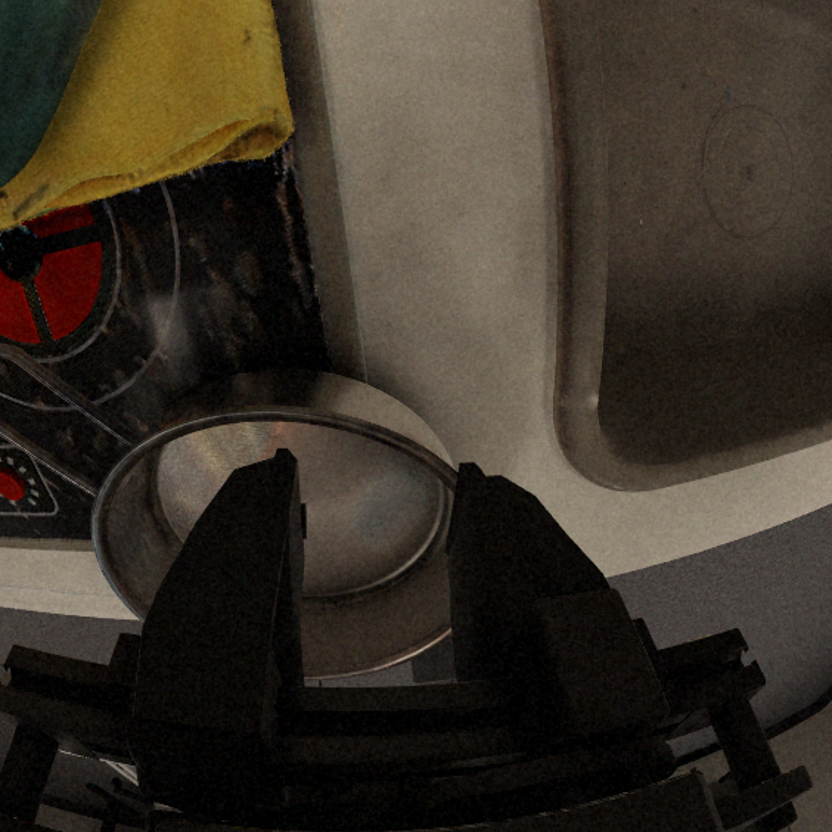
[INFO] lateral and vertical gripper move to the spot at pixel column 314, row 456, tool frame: 1.4cm to the left; 2.0cm down
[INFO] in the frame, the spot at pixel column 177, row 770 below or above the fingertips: below
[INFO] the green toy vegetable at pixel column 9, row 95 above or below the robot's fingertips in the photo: above
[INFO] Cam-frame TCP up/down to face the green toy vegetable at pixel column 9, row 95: up
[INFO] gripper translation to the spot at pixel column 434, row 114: 1.4cm to the right; 6.4cm up; 4.9cm forward
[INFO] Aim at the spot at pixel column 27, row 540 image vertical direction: down
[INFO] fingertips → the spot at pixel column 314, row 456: 4.8cm
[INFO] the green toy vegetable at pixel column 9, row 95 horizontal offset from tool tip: 6.5cm to the left
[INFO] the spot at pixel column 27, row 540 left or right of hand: left
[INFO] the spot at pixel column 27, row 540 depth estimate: 15.5cm
